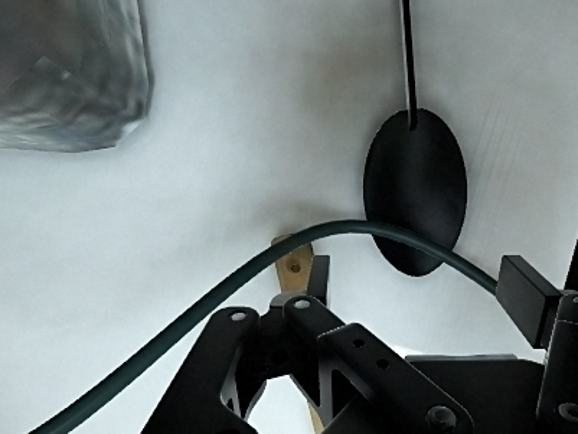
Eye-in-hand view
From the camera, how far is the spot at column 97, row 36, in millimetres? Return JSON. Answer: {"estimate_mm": 217}
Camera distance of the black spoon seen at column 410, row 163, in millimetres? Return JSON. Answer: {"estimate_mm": 235}
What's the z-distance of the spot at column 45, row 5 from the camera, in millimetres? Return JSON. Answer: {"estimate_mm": 186}
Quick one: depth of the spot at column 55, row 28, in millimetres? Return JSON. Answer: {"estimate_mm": 192}
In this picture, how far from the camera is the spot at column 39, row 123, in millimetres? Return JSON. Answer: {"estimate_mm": 218}
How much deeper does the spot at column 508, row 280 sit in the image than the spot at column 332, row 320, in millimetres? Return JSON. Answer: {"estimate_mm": 35}
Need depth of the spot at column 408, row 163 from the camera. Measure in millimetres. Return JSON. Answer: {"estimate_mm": 235}
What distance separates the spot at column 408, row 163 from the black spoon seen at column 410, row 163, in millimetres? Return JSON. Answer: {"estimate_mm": 1}
